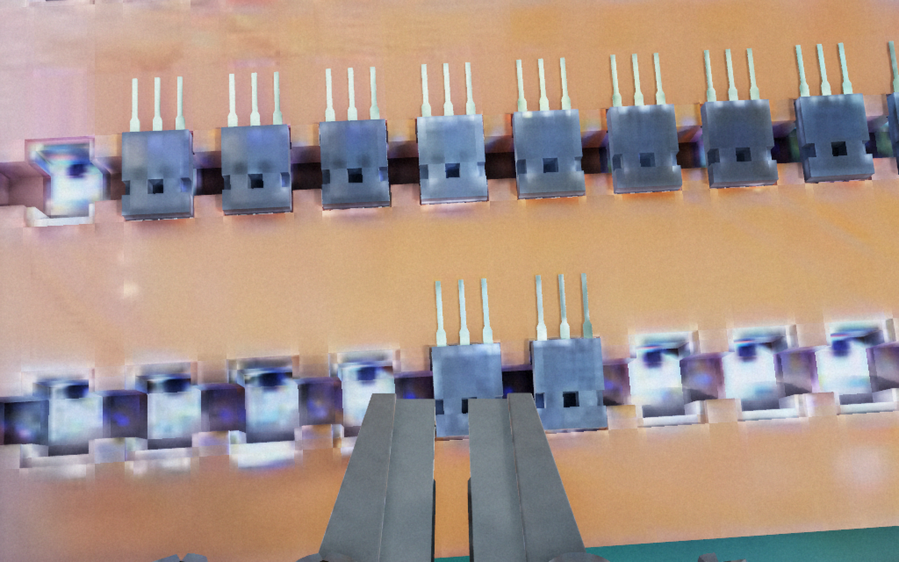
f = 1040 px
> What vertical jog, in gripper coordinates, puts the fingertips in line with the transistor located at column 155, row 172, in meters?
up 0.038 m
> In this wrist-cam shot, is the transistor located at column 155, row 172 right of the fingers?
no
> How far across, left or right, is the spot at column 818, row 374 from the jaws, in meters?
right 0.091 m
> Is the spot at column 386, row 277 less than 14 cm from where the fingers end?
yes
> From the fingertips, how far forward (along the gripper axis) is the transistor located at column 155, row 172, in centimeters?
6.5 cm
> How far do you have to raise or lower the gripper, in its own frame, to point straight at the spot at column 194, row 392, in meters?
down 0.013 m
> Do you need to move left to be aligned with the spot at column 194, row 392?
yes
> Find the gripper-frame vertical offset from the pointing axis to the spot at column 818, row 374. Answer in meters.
down 0.011 m
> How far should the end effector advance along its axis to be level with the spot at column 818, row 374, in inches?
2.3 in
